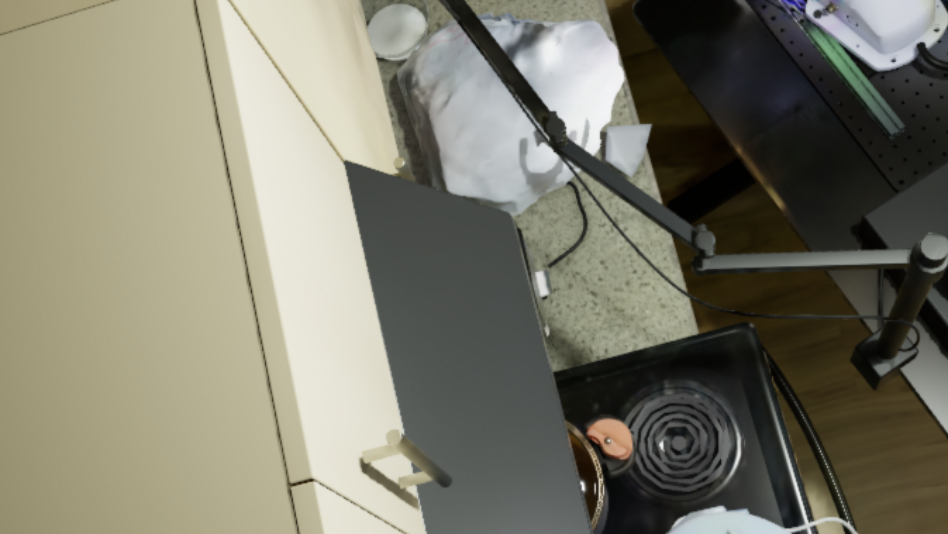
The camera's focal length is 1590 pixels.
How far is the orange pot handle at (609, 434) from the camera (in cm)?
215.4
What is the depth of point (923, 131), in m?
2.37
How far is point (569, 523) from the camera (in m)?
1.44
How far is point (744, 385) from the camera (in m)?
2.28
